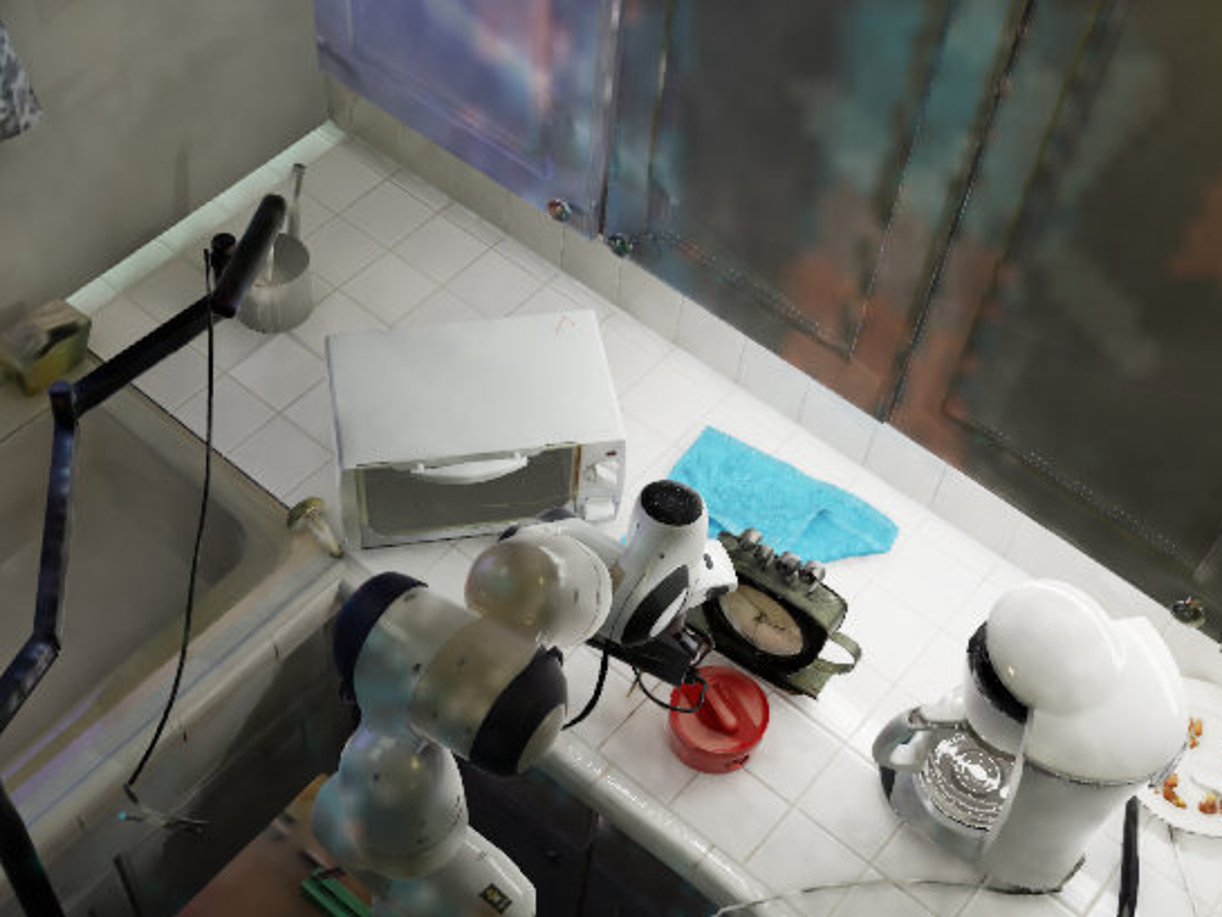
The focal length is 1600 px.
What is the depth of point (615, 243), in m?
1.732
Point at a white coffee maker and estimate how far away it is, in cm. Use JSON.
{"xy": [1111, 709], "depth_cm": 163.8}
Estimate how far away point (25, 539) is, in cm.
231.7
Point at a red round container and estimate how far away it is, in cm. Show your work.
Location: (711, 743)
Edges: (687, 766), (750, 678)
Span in pixels = sqrt((750 - 687)^2 + (766 - 678)^2) = 108 px
Real span ≈ 13.2 cm
Depth = focal length * real span / span in pixels = 1600 * 13.2 / 108 = 195.6 cm
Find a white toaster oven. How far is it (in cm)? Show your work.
Location: (496, 411)
Edges: (332, 444), (618, 411)
Span in pixels = sqrt((618 - 332)^2 + (444 - 411)^2) = 288 px
Real span ≈ 36.0 cm
Depth = focal length * real span / span in pixels = 1600 * 36.0 / 288 = 200.0 cm
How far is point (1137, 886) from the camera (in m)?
1.857
